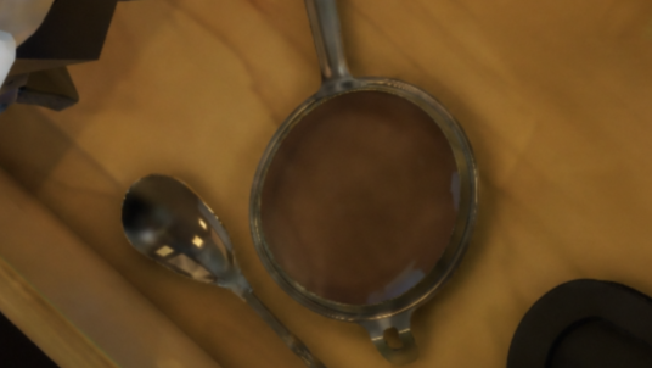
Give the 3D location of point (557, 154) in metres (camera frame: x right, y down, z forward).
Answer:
(0.070, -0.009, 1.112)

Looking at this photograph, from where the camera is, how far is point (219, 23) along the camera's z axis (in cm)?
115.6

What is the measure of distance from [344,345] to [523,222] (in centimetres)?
6.9

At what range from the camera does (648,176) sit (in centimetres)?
110.1

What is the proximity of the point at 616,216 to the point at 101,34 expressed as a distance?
0.342 metres

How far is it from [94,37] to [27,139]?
1.287ft

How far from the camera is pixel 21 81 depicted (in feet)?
2.816

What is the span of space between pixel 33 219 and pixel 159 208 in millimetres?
40

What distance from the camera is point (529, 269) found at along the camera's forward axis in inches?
43.79

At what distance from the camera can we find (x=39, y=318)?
107.6 centimetres

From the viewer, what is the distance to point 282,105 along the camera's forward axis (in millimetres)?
1146

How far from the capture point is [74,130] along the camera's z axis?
1172mm

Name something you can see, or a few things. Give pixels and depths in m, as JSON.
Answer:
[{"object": "bar spoon", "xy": [162, 230], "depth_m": 1.152}, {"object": "small mesh strainer", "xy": [357, 246], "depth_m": 1.112}]

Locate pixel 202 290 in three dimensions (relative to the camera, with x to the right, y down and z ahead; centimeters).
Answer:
(-3.9, 3.3, 115.1)

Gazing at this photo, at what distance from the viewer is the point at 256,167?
1.148 m
